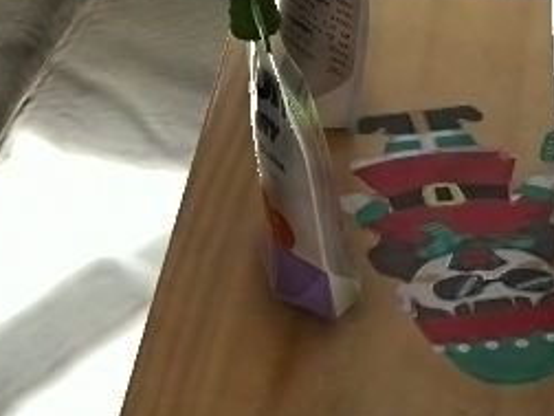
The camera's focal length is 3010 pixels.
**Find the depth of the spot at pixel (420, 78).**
46.1 inches

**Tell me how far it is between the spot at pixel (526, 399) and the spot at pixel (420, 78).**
7.8 inches

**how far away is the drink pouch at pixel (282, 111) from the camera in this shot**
39.6 inches

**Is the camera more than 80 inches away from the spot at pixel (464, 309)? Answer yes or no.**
No

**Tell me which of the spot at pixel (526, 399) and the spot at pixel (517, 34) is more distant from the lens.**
The spot at pixel (517, 34)

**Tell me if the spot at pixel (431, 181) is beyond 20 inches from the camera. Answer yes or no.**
Yes

